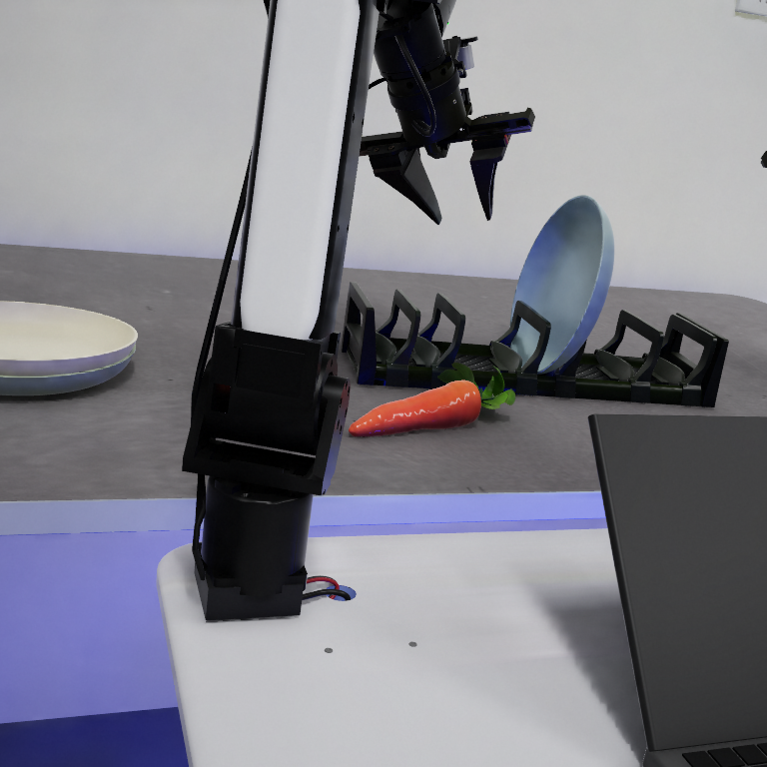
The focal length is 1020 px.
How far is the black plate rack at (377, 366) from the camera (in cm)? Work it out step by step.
Real size: about 40.9 cm
Opposite edges: (342, 331), (722, 367)
Size in the image = sqrt((722 - 342)^2 + (367 - 331)^2) = 382 px
Depth = focal length * real size / size in the image = 1020 * 40.9 / 382 = 109.2 cm
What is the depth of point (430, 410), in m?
0.904
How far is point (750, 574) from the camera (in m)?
0.561
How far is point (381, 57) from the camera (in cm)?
82.6
